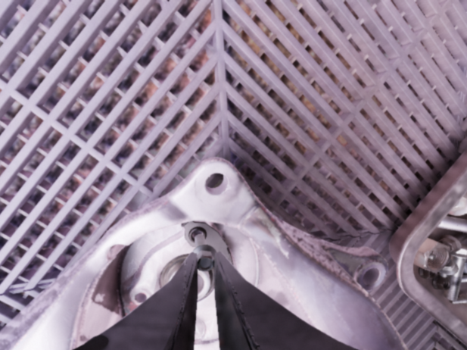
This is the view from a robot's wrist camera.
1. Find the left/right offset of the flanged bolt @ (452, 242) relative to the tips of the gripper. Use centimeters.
Right 20.3 centimetres
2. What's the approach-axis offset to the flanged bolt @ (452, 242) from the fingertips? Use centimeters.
6.2 centimetres
